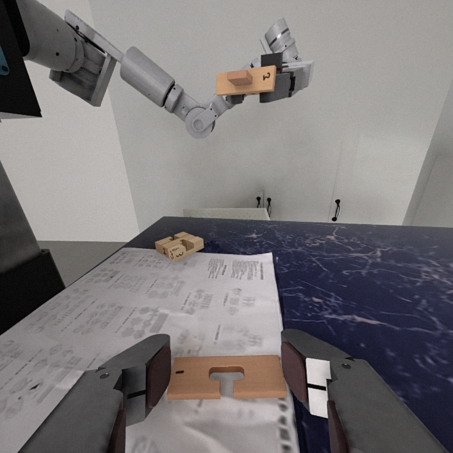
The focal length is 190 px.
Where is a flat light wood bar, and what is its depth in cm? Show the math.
Pixel: (235, 76)
Edges: (227, 79), (252, 76)
Apparent size = sqrt((252 - 227)**2 + (79 - 76)**2) = 25 px
Physical size ~ 3.7 cm
Distance from the camera = focal length * physical size / apparent size = 190 * 3.7 / 25 = 28.1 cm
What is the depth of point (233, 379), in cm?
16.2
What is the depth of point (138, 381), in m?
0.123
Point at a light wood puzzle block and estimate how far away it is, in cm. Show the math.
Pixel: (195, 243)
Edges: (169, 256), (203, 239)
Apparent size = sqrt((203 - 169)**2 + (256 - 239)**2) = 38 px
Physical size ~ 6.8 cm
Distance from the camera = focal length * physical size / apparent size = 190 * 6.8 / 38 = 34.0 cm
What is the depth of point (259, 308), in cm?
23.1
